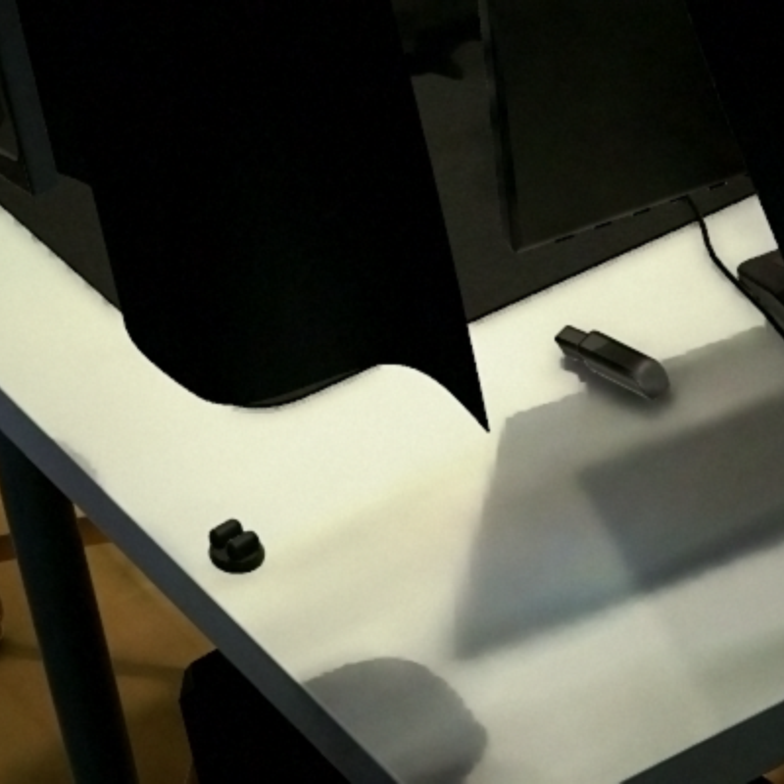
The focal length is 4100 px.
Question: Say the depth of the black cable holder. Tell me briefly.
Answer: 6.5 ft.

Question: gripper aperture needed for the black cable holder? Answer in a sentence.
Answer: It measures about 0.1 ft.

